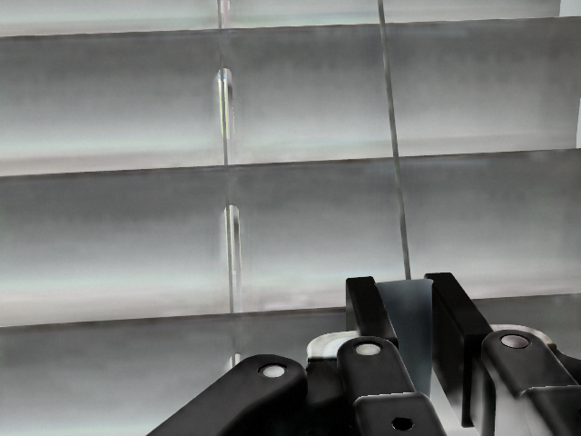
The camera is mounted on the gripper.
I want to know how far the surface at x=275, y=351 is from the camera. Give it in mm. 181mm.
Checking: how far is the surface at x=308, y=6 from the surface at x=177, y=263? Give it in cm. 9cm.
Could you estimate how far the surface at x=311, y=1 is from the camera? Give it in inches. 8in.
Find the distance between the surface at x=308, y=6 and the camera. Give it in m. 0.21m.
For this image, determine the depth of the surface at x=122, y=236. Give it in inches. 7in.
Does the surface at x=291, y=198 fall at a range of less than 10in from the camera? Yep.
